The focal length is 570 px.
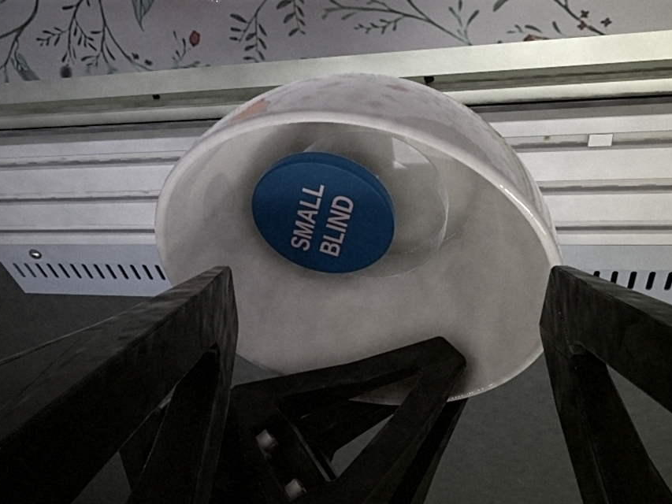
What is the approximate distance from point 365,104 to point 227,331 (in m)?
0.061

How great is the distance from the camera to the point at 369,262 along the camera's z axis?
200mm

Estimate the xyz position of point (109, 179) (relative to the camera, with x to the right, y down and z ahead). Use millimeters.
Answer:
(-152, -48, 389)

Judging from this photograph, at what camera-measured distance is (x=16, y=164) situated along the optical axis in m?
0.407

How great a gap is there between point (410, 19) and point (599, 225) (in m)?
0.172

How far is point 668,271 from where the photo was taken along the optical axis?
1.160 ft

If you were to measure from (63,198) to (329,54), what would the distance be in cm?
24.1

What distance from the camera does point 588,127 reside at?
294mm

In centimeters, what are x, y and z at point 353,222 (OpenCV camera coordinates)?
(0.6, -1.0, 18.9)

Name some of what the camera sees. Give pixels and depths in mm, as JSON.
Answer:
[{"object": "blue small blind button", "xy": [350, 232], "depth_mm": 192}, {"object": "clear dealer button", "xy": [423, 182], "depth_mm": 179}]

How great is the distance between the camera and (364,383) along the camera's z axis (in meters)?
0.195

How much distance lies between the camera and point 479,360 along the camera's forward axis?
192 millimetres

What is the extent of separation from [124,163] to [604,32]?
0.953ft

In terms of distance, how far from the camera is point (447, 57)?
30.1 cm

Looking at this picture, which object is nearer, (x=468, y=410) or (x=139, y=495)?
(x=139, y=495)

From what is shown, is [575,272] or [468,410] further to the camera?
[468,410]

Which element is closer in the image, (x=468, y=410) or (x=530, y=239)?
(x=530, y=239)

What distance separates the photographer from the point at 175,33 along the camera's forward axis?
0.301 m
